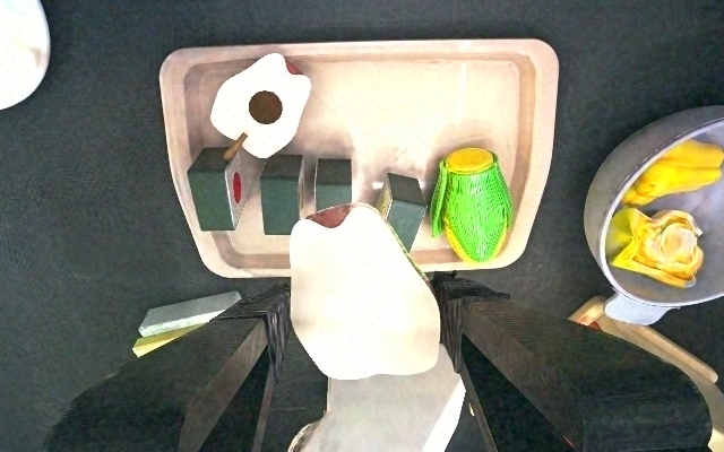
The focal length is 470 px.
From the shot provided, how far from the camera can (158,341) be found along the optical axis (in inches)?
12.59

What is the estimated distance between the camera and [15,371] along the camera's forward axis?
37.3 cm

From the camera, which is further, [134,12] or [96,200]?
[96,200]

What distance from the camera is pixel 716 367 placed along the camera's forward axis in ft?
1.314

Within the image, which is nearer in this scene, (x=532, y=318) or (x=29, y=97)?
(x=532, y=318)

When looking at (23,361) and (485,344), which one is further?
(23,361)

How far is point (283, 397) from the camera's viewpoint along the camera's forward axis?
1.313ft

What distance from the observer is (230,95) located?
9.55 inches

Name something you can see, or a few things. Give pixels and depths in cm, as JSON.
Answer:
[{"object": "white toy food", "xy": [263, 113], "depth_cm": 24.8}, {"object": "yellow green toy", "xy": [475, 222], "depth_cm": 26.4}, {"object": "halved yellow pepper", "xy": [654, 245], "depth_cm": 28.5}, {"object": "dark green block", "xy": [210, 191], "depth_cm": 25.4}]

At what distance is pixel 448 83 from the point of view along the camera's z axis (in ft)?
0.874

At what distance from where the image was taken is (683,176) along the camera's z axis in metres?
0.271

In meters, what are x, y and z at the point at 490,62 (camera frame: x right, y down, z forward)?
(0.072, -0.091, 0.261)

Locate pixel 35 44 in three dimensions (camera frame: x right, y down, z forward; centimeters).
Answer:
(-16.9, -9.4, 24.2)

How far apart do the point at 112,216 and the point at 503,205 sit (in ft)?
0.809

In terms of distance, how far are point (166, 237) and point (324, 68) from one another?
0.156 metres

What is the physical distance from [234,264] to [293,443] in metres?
0.120

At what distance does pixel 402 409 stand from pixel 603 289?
6.94 inches

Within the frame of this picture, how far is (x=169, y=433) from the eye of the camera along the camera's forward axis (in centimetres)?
6.7
